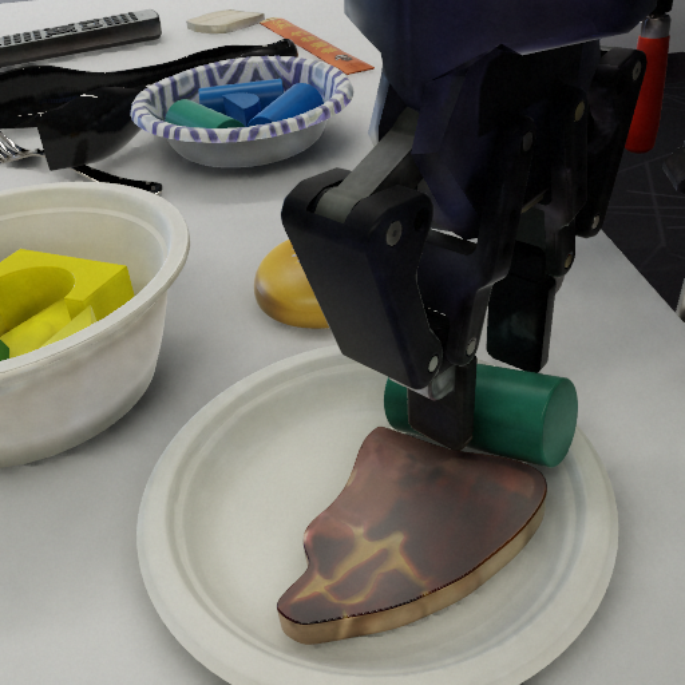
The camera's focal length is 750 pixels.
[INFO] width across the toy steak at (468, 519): 5.1 cm.
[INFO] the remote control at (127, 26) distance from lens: 76.4 cm.
